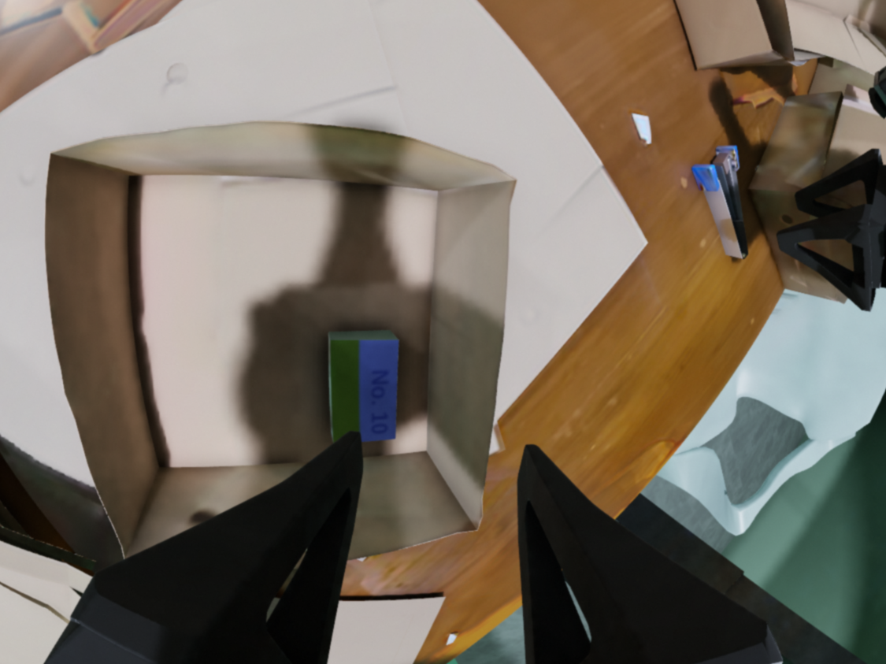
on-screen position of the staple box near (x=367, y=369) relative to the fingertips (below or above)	Above.
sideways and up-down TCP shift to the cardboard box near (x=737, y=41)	Right by 193mm, then up by 162mm.
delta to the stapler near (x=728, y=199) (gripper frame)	Right by 211mm, then up by 42mm, then forward by 212mm.
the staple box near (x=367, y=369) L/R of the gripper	Left.
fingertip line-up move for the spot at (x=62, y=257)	Left by 122mm, then up by 57mm.
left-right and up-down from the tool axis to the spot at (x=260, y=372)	Left by 92mm, then down by 25mm.
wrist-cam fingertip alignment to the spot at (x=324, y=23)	Left by 59mm, then up by 133mm.
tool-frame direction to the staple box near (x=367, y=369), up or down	Down.
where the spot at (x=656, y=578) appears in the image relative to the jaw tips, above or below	Below.
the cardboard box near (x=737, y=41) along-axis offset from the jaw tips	188mm.
